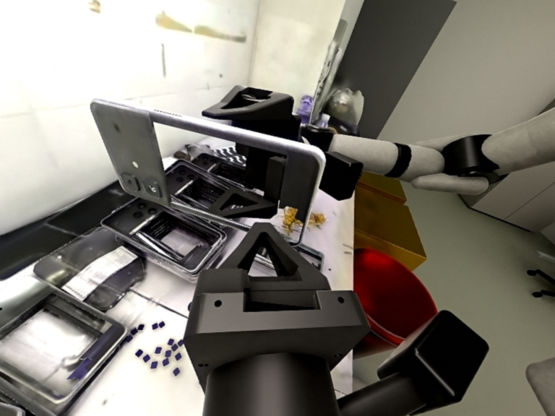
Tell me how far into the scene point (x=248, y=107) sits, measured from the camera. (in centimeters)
Around 16.7 cm

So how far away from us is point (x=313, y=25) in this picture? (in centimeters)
Around 75.1 cm

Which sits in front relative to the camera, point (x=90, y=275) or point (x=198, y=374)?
Point (x=198, y=374)

